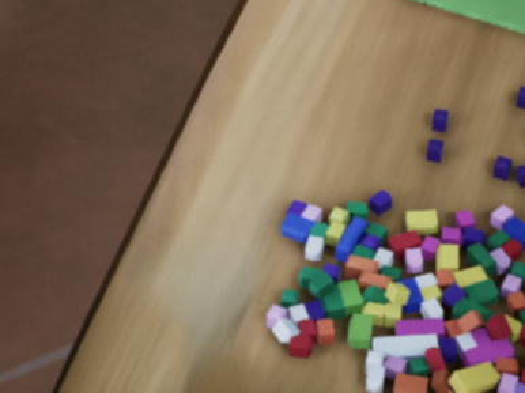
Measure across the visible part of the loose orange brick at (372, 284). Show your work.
True size ≈ 1.6 cm
Edges: (357, 280), (386, 288)
Apparent size = √((386 - 357)² + (288 - 280)²) = 30 px
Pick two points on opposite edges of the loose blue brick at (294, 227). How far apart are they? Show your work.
True size ≈ 1.6 cm
Edges: (282, 223), (309, 232)
Apparent size = √((309 - 282)² + (232 - 223)²) = 28 px
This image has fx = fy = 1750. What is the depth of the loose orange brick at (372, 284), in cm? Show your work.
Distance = focal length · true size / apparent size = 1750 · 1.6 / 30 = 93.3 cm
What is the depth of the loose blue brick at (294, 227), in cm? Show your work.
Distance = focal length · true size / apparent size = 1750 · 1.6 / 28 = 100.0 cm
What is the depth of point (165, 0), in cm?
179.0
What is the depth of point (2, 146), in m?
1.645
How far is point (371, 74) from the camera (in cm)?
102.9
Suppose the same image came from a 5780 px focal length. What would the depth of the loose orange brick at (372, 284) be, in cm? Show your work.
Distance = focal length · true size / apparent size = 5780 · 1.6 / 30 = 308.3 cm
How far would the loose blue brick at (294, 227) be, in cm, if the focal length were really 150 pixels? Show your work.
Distance = focal length · true size / apparent size = 150 · 1.6 / 28 = 8.6 cm
